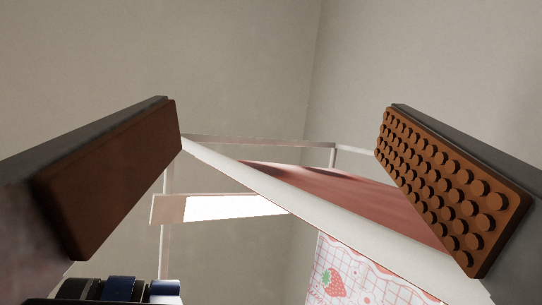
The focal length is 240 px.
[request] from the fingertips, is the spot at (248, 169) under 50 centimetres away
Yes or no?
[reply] yes
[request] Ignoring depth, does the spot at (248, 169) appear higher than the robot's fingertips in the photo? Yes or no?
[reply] no
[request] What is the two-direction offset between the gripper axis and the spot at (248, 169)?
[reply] left by 3.9 centimetres and down by 13.0 centimetres
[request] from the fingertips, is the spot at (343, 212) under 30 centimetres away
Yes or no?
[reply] yes
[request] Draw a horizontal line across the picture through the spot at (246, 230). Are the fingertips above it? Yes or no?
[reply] yes
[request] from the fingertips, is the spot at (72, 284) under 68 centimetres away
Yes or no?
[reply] yes
